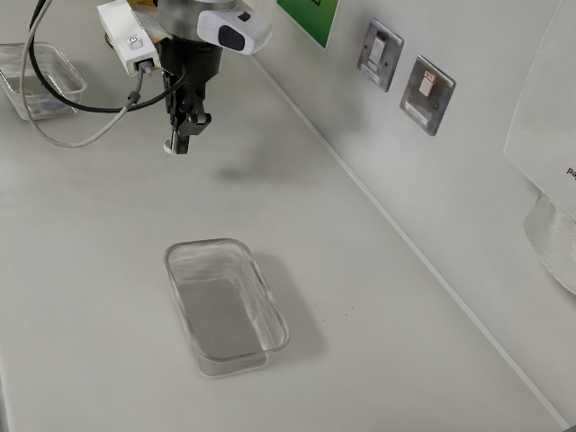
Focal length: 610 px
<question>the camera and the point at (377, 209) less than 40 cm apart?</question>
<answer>No</answer>
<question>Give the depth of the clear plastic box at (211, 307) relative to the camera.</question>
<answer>Approximately 73.2 cm</answer>
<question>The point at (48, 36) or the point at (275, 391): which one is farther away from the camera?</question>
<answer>The point at (48, 36)</answer>
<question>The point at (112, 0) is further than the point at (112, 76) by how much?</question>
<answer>Approximately 26.4 cm</answer>
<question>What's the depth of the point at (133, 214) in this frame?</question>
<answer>Approximately 83.3 cm</answer>
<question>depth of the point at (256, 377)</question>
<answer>Approximately 67.1 cm</answer>
